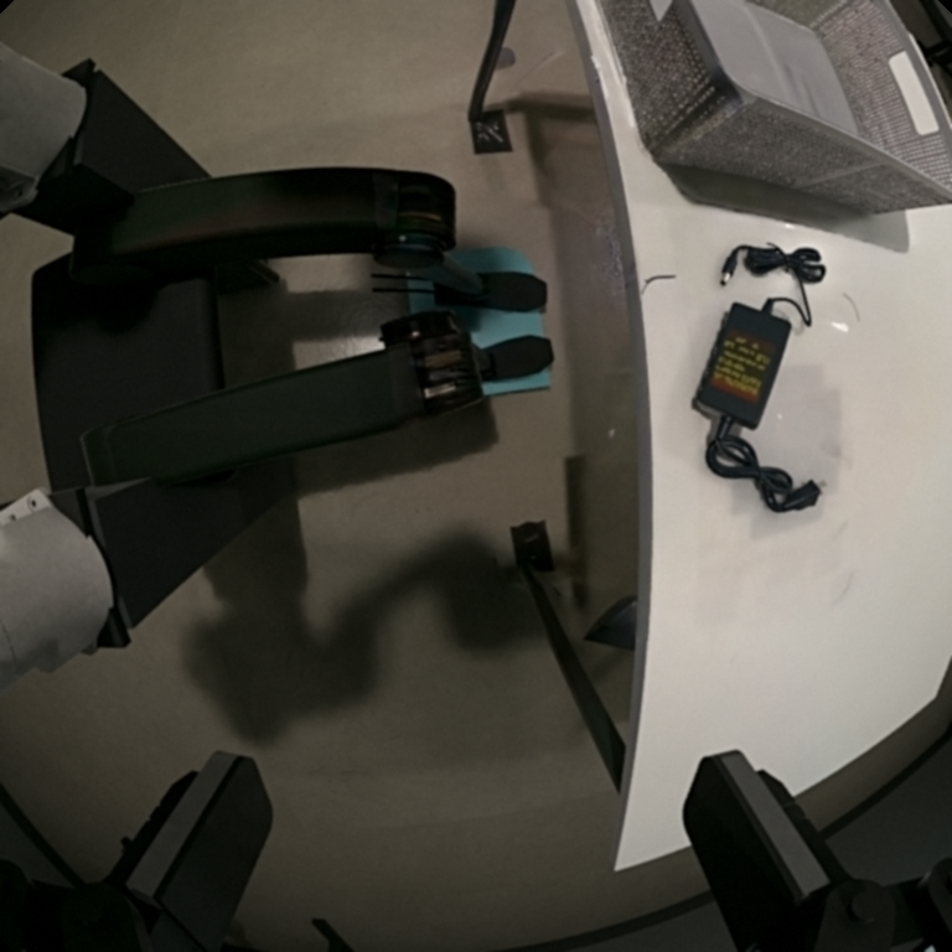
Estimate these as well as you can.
- Left or right: which way must the jaws travel to line up with the gray container seen at (745, 114)?
- Right.
- How far ahead, along the approach direction, is the black power cord seen at (736, 399) from the gripper fingers (cm)? No need to be exact. Write numbers in words.
- Twenty-three centimetres.
- does the tool need to go right to center on the black power cord seen at (736, 399)
Write 1 for yes and 0 for no.
- 1
- In this wrist-cam shot, is point (646, 615) right of the fingers? Write 1 for yes and 0 for no.
- 1
- Depth of the gray container seen at (745, 114) from the viewer (cm)? No need to be exact. Write numbers in words.
- Nineteen centimetres.
- The gripper must shift which way to line up with point (31, 617), left or right?
- Left.
- how far r the fingers from point (712, 652)
Answer in cm. No need to be exact. Write numbers in words.
- Thirty-nine centimetres.
